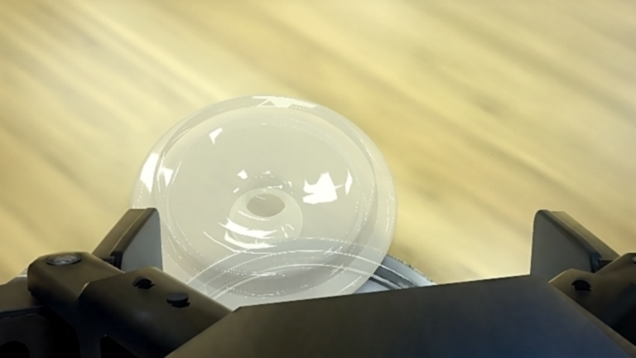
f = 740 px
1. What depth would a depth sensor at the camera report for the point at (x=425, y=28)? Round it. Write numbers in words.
thirty-two centimetres
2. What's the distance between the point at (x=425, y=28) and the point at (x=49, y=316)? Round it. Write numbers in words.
twenty-three centimetres
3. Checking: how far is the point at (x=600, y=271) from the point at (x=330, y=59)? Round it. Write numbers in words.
twenty centimetres
